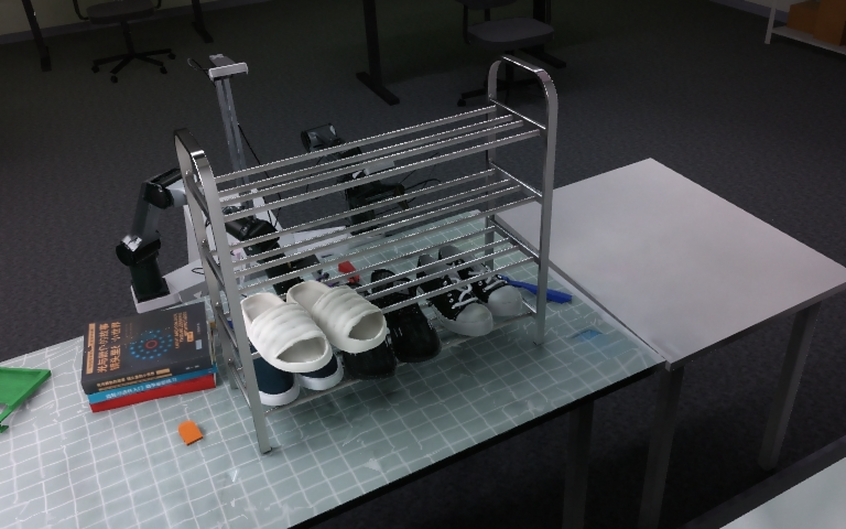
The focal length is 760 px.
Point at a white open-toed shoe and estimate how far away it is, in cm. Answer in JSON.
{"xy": [282, 346], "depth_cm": 133.8}
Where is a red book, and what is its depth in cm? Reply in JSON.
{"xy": [182, 389], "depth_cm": 162.7}
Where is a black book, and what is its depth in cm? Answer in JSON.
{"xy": [109, 342], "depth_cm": 163.7}
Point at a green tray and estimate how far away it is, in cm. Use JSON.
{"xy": [17, 391], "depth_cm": 165.3}
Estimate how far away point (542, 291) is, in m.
1.628
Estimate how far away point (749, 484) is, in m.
2.280
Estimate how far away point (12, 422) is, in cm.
159.5
